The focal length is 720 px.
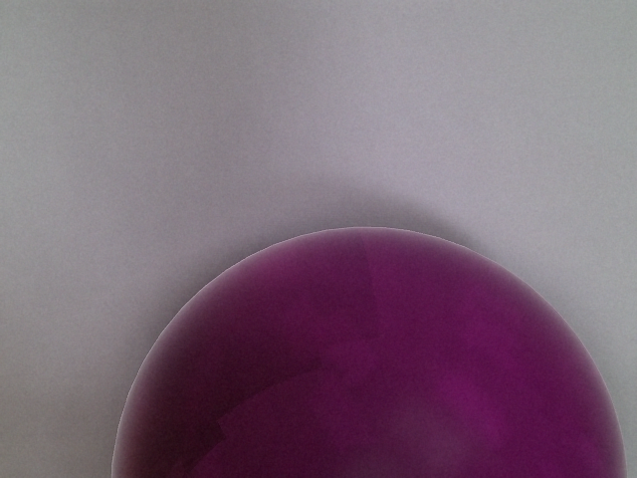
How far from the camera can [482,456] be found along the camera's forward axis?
7.9 centimetres

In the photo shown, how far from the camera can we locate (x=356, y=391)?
7.9 centimetres

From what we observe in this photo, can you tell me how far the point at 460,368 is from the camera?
0.081m

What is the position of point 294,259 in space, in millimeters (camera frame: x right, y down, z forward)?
(-3, 3, 93)

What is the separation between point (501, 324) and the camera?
0.086 metres

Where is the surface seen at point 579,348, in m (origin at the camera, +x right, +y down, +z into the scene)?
(0.034, 0.014, 0.095)

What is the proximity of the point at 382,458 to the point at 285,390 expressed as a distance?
1.3cm

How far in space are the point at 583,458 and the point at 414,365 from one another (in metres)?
0.024

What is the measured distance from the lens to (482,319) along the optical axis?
0.281 feet

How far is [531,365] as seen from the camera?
0.279 feet

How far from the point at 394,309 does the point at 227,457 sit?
2.5 centimetres

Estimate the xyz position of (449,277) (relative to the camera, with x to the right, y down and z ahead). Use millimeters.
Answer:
(16, 5, 90)

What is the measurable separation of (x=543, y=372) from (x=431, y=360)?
15 millimetres

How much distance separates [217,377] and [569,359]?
44 mm

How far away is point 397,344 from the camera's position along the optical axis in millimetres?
82

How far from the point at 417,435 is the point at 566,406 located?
0.020m

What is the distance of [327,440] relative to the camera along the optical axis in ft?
0.257

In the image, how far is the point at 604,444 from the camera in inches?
3.51
